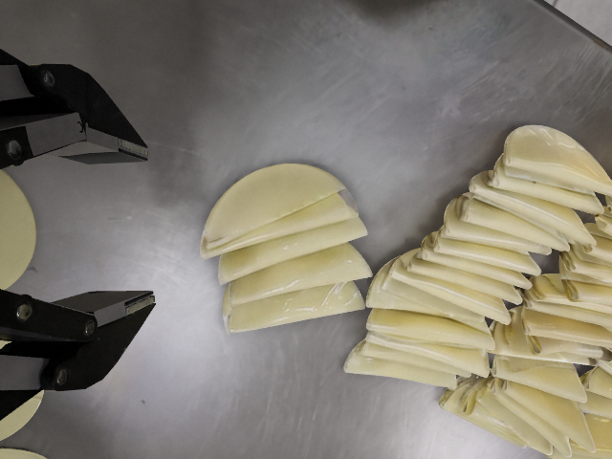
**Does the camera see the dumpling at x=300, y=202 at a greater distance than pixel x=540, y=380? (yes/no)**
no

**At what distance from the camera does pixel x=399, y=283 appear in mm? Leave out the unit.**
244

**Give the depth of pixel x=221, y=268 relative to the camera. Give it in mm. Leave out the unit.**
226

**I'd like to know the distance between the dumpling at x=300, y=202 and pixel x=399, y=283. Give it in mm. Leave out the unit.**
85

